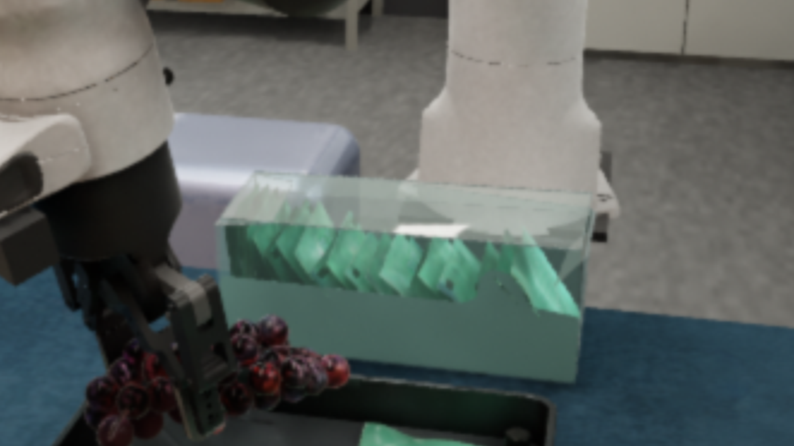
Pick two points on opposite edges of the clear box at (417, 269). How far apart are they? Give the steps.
True size ≈ 24.1 cm
Opposite edges: (215, 247), (584, 288)
Size in pixels = sqrt((584 - 215)^2 + (288 - 247)^2) = 371 px
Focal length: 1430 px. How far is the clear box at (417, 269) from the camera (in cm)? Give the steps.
Depth = focal length * true size / size in pixels = 1430 * 24.1 / 371 = 92.9 cm
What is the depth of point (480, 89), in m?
1.148
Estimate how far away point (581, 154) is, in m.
1.171
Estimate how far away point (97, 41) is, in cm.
64.8
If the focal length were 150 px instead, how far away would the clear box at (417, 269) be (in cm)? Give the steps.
Depth = focal length * true size / size in pixels = 150 * 24.1 / 371 = 9.7 cm
